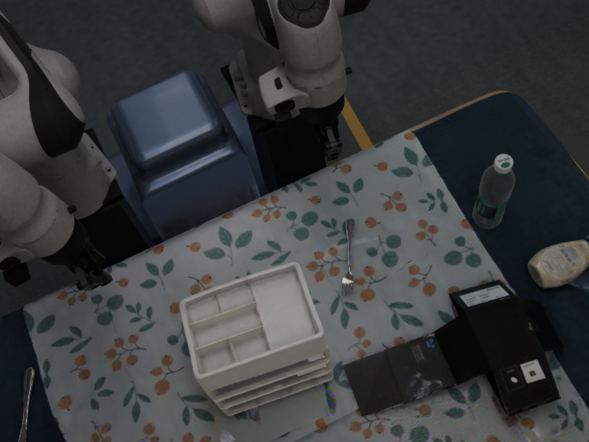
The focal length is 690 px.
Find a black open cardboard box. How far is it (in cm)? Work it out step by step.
Pixel: (411, 367)
Opposite edges: (355, 398), (553, 329)
Size in pixels = √((553 - 355)² + (398 - 329)²) = 210 px
True size ≈ 38.3 cm
Distance = focal length · true size / size in pixels = 690 · 38.3 / 210 = 125.8 cm
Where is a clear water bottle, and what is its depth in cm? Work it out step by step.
Pixel: (489, 209)
Opposite edges: (478, 193), (507, 202)
Size in pixels = √((507 - 478)² + (202 - 193)²) = 30 px
True size ≈ 5.6 cm
Distance = focal length · true size / size in pixels = 690 · 5.6 / 30 = 128.8 cm
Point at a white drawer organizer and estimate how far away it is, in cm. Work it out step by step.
Pixel: (274, 322)
Opposite edges: (191, 362), (318, 317)
Size in pixels = √((318 - 191)² + (362 - 317)²) = 135 px
True size ≈ 21.4 cm
Distance = focal length · true size / size in pixels = 690 · 21.4 / 135 = 109.4 cm
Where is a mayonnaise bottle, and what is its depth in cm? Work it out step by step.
Pixel: (582, 252)
Opposite edges: (562, 243), (578, 275)
Size in pixels = √((578 - 562)² + (275 - 243)²) = 36 px
True size ≈ 6.8 cm
Distance = focal length · true size / size in pixels = 690 · 6.8 / 36 = 130.3 cm
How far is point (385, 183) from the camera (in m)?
1.484
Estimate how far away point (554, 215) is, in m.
1.414
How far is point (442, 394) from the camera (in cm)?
127.4
